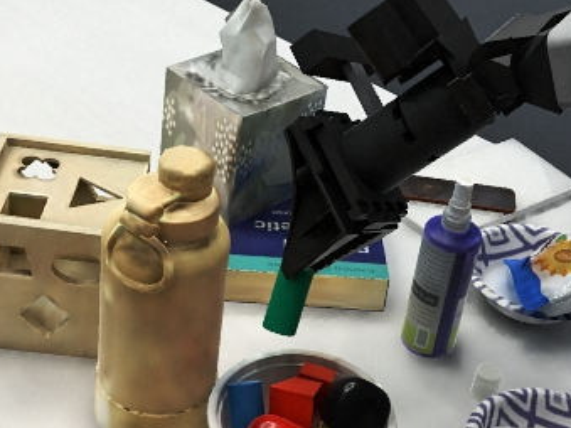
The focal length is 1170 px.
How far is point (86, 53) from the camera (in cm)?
150.2
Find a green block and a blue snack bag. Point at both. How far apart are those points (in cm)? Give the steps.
Green block: pixel (287, 324), depth ~ 94.5 cm
Blue snack bag: pixel (570, 288), depth ~ 109.9 cm
Offset in the image plane ~ 26.2 cm
Depth offset = 109.9 - 94.5 = 15.4 cm
Total distance = sqrt(offset in the image plane**2 + depth offset**2) = sqrt(26.2**2 + 15.4**2) = 30.4 cm
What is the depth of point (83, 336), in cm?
103.3
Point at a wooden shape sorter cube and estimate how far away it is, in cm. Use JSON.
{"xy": [58, 278], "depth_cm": 99.7}
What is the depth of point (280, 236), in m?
1.162
